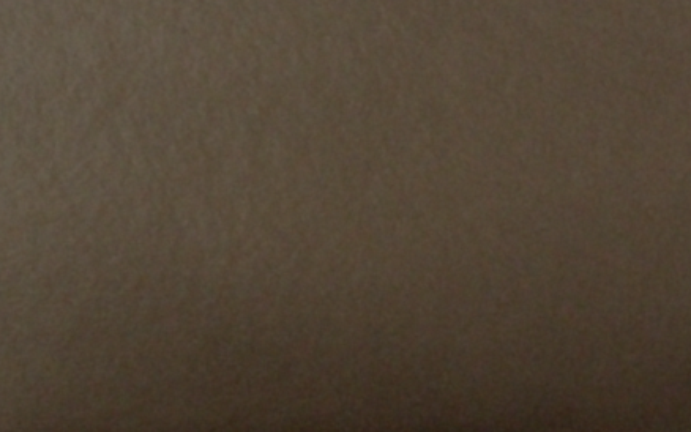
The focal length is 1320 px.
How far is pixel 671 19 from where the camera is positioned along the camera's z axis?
7.7 cm

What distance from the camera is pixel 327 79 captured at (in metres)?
0.08

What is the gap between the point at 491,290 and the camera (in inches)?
3.26

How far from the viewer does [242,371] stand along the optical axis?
8.5 centimetres

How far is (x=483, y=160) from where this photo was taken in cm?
8.0

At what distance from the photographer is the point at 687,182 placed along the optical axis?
80 mm

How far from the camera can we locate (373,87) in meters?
0.08

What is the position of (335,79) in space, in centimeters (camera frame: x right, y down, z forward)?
(-0.1, -0.8, 7.8)

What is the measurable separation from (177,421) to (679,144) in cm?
3.6

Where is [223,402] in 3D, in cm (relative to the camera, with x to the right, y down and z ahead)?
(-0.8, 1.2, 8.6)

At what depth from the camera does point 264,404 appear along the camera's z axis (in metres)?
0.09

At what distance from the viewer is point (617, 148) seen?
0.261 ft

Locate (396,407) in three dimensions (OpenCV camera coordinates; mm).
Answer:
(3, 13, 86)
